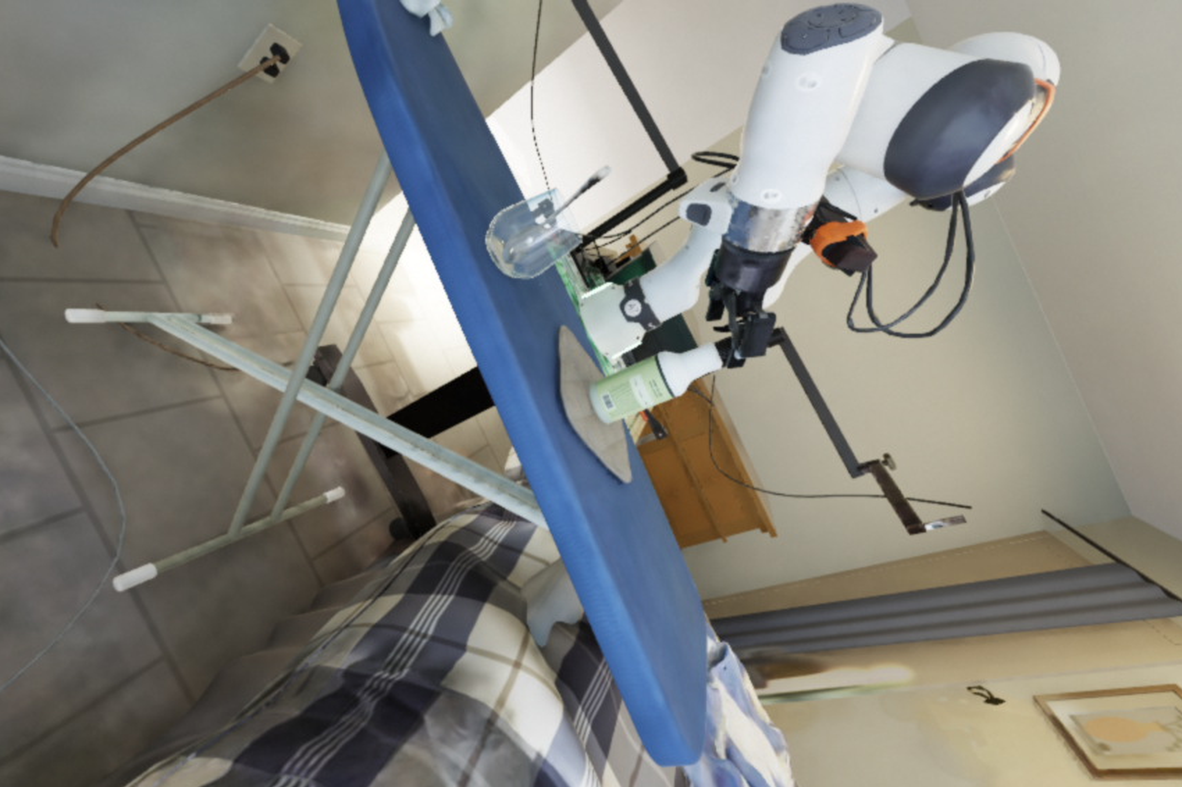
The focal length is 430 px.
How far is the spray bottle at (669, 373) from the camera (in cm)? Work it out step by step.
Physical size ~ 18.8 cm
Edge pixels: (592, 407), (718, 353)
Size in pixels = sqrt((718 - 592)**2 + (407 - 353)**2) = 137 px
Depth = focal length * physical size / size in pixels = 430 * 18.8 / 137 = 59.0 cm
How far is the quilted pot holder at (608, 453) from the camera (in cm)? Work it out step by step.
Physical size ~ 22.9 cm
Edge pixels: (557, 332), (619, 478)
Size in pixels = sqrt((619 - 557)**2 + (478 - 332)**2) = 159 px
Depth = focal length * physical size / size in pixels = 430 * 22.9 / 159 = 61.9 cm
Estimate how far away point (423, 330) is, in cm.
186.6
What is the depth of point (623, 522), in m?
0.594
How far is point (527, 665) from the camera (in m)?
0.602
